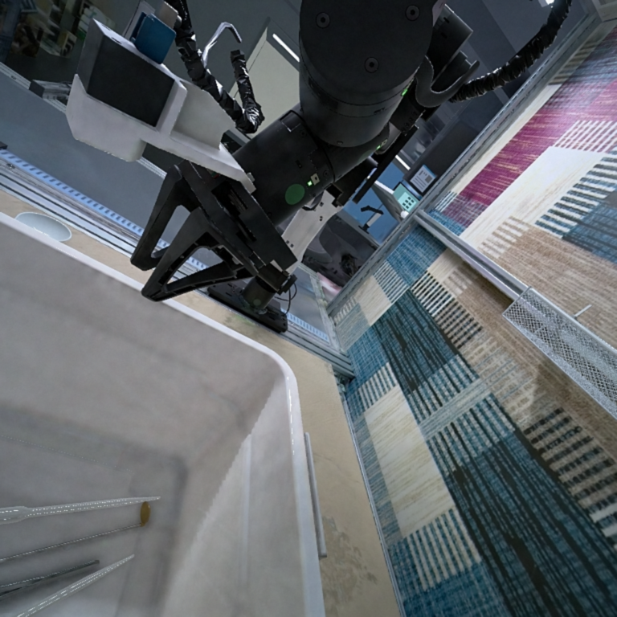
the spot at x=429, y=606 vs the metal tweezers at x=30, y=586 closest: metal tweezers at x=30, y=586
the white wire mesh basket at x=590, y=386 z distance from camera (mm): 378
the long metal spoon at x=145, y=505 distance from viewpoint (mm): 300
